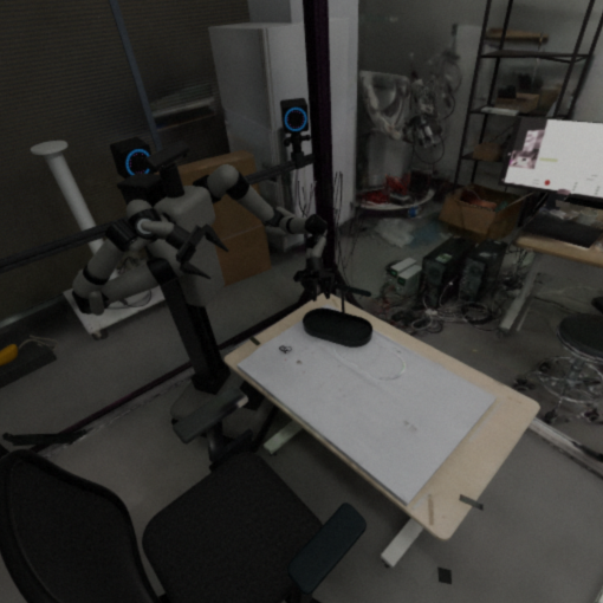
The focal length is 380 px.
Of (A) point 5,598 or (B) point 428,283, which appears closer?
(A) point 5,598

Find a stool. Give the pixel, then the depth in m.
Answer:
(584,337), 1.653 m

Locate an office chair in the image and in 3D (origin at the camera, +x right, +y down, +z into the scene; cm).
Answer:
[47, 514], at (-54.4, 46.3, 79.2)

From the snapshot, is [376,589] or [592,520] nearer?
[376,589]

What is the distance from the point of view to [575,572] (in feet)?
4.26

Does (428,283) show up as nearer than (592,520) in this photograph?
No

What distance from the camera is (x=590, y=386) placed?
1982 mm

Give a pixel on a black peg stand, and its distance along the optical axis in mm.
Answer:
[341, 330], 1557 mm

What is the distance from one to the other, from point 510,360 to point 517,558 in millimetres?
1123

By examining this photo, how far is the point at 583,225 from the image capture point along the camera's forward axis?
2066 mm

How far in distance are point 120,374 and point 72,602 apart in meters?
1.88

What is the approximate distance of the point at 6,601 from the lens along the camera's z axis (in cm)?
140.3

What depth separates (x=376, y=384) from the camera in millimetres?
1316

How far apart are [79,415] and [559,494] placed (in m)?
2.44

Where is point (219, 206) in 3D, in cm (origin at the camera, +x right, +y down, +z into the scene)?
(-54.9, -61.9, 270.8)

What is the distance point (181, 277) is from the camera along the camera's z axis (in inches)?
56.74

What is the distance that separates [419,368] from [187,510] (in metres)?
0.94

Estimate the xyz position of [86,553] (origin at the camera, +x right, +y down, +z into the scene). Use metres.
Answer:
(-0.479, 0.569, 0.810)

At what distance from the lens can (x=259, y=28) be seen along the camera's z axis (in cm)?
226.4

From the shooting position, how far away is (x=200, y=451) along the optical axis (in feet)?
6.13
